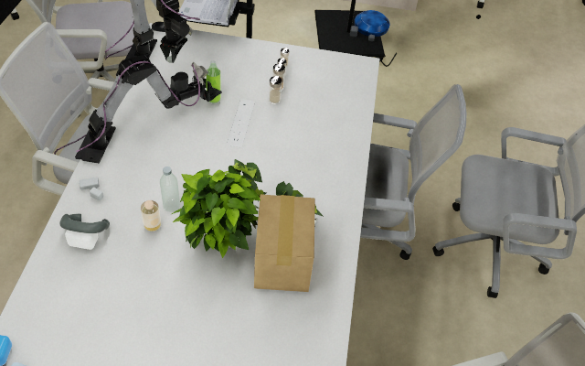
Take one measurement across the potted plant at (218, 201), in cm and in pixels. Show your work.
Physical size: about 29.0 cm
Opposite edges: (208, 248), (226, 171)
Size in pixels = sqrt((226 - 208)^2 + (248 - 171)^2) = 79 px
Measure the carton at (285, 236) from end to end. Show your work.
Physical size: about 33.9 cm
Opposite edges: (282, 289), (288, 195)
Size in pixels = sqrt((288 - 282)^2 + (289 - 195)^2) = 94 px
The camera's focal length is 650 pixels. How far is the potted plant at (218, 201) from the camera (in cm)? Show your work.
Distance = focal length * physical size / size in pixels = 650 * 29.0 / 79 = 238.6 cm
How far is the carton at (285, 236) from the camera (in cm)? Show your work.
Distance = focal length * physical size / size in pixels = 650 * 33.9 / 94 = 234.4 cm
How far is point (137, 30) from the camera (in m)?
2.996
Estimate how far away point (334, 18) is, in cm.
455.6
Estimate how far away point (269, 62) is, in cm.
316.8
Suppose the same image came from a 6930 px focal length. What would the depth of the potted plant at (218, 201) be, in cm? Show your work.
Distance = focal length * physical size / size in pixels = 6930 * 29.0 / 79 = 2543.9 cm
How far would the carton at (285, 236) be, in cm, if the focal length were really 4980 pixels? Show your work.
Distance = focal length * physical size / size in pixels = 4980 * 33.9 / 94 = 1796.0 cm
